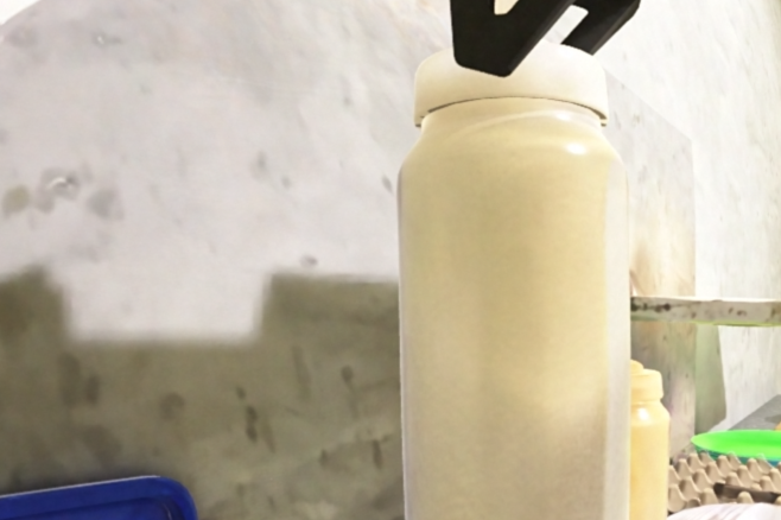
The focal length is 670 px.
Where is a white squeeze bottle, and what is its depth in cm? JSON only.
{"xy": [470, 217], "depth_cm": 16.0}
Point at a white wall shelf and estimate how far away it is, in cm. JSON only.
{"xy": [735, 315], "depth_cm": 77.6}
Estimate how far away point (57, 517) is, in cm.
28.9
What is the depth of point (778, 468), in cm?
90.3
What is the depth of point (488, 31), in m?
0.156
